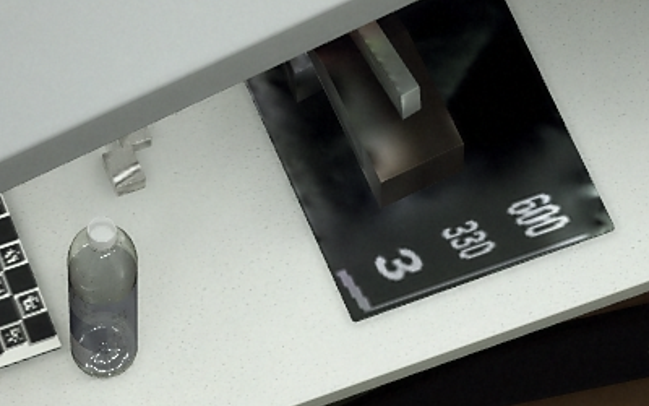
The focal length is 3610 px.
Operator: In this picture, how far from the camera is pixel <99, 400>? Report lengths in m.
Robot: The depth is 3.86 m.
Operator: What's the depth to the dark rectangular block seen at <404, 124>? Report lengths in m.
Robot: Maybe 3.89 m.
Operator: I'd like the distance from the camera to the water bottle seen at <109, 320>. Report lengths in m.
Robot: It's 3.74 m away.
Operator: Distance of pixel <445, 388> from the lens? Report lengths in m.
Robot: Around 4.00 m.
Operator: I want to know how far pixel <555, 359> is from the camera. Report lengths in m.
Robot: The depth is 4.06 m.
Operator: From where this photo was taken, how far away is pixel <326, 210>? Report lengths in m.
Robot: Looks like 3.98 m.
